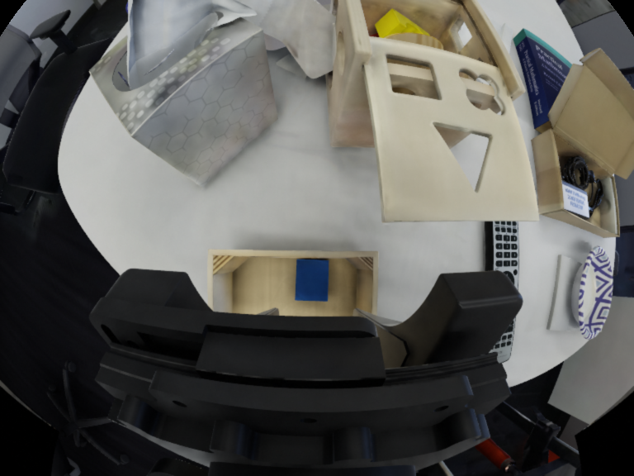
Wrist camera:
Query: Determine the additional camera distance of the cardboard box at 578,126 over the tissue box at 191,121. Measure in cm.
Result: 6.3
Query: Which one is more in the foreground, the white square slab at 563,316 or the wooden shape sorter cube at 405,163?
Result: wooden shape sorter cube
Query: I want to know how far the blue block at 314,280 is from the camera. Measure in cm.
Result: 23.1
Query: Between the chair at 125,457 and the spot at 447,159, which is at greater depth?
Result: chair at 125,457
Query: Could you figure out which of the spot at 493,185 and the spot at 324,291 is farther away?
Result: spot at 324,291
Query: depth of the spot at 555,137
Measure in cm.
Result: 25.0
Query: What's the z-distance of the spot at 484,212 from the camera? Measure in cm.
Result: 13.1
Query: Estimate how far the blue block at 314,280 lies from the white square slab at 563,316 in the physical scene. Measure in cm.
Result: 39.4
